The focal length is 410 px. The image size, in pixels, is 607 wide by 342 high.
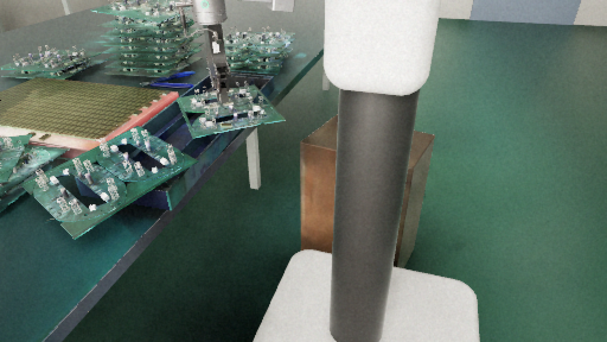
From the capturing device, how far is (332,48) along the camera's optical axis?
579 millimetres

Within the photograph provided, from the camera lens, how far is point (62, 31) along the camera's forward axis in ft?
4.89

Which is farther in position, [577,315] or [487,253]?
[487,253]

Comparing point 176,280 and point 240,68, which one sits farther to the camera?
point 176,280

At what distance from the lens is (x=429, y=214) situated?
5.841ft

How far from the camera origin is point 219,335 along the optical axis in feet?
4.19

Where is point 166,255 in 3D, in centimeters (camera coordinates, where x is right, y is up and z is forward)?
(-52.0, -32.2, 157.1)

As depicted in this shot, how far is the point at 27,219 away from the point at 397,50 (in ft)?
1.86

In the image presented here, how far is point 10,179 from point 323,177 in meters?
0.86

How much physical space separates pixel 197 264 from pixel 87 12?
1.17 metres

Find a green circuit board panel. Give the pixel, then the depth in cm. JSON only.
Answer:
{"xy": [71, 209], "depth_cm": 55.9}

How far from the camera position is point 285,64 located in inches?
45.98

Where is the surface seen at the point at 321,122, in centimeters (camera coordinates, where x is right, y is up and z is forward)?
(11.3, 29.5, 254.0)

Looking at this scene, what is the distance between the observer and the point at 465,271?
4.924 feet

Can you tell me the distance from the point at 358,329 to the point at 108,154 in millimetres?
623

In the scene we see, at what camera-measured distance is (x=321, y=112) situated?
8.771 ft

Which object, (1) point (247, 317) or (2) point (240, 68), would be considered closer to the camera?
(2) point (240, 68)

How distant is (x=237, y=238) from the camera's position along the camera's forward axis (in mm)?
1655
